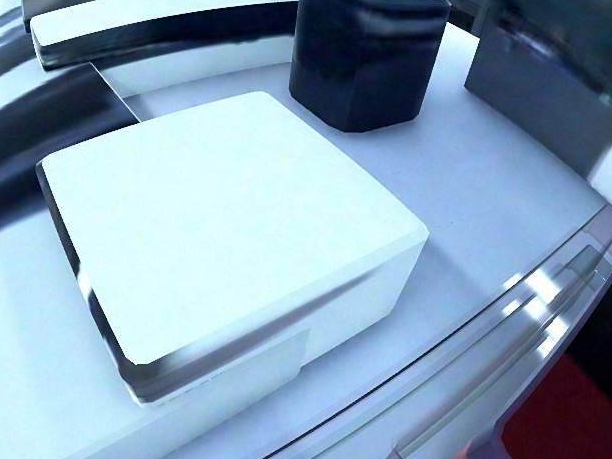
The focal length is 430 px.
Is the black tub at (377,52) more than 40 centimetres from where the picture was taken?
no
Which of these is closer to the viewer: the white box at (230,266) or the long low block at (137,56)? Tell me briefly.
Closer: the white box
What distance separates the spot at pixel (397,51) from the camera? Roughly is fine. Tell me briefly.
It's about 22 centimetres away.
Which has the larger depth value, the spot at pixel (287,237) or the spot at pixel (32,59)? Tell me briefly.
the spot at pixel (32,59)
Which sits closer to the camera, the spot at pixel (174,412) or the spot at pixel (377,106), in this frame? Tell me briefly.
That would be the spot at pixel (174,412).
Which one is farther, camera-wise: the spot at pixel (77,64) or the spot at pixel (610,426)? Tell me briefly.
The spot at pixel (77,64), by depth.
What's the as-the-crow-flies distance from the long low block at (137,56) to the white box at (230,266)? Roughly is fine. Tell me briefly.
The distance is about 20 centimetres.
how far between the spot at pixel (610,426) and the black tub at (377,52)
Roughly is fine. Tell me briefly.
The distance is about 20 centimetres.
